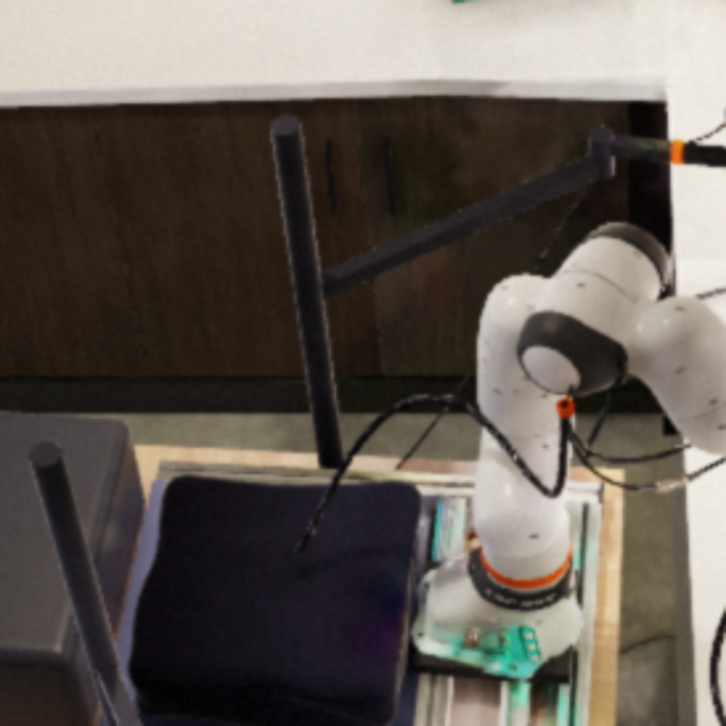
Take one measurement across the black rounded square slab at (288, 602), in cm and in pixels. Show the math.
True size ≈ 36.8 cm
Edges: (140, 596), (418, 609)
Size in the image = √((418 − 140)² + (609 − 596)²) = 278 px
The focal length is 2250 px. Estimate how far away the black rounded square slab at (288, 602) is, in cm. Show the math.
Depth = focal length × true size ÷ size in the image = 2250 × 36.8 ÷ 278 = 297.8 cm
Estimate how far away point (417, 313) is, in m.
4.127
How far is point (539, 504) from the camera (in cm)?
265.8
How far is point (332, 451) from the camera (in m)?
3.210
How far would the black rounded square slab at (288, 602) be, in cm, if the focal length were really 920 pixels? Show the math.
Depth = focal length × true size ÷ size in the image = 920 × 36.8 ÷ 278 = 121.8 cm
